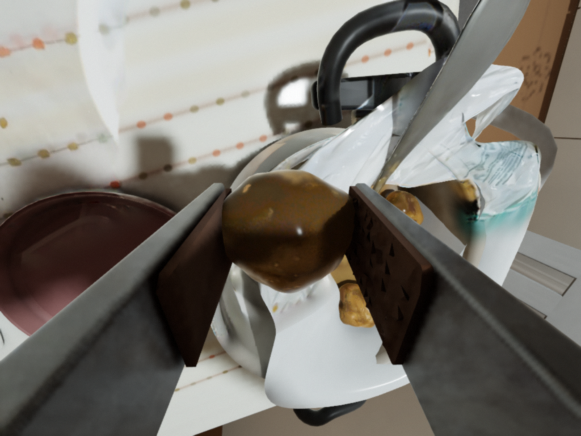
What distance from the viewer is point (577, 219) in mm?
1062

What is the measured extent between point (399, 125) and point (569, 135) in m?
1.532

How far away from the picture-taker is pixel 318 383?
194 mm

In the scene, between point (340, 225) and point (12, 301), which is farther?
point (12, 301)

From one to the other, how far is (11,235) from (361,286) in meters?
0.272

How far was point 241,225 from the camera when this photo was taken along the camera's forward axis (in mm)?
63

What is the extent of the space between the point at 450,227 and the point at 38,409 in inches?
9.44

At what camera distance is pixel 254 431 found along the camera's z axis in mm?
1443

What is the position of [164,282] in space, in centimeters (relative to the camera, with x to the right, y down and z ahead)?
(-2.0, 1.0, 3.7)

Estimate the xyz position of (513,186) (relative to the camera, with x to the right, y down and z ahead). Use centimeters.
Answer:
(14.7, -2.1, 15.1)

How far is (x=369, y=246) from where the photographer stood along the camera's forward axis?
6.1cm

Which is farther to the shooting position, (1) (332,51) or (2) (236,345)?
(2) (236,345)

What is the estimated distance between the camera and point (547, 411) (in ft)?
0.071

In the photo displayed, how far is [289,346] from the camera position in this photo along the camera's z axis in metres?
0.172

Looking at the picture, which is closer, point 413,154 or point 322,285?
point 413,154

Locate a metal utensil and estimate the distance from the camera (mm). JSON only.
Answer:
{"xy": [468, 56], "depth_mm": 90}

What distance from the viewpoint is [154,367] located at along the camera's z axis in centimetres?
3.7

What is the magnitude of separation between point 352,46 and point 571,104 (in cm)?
155.5
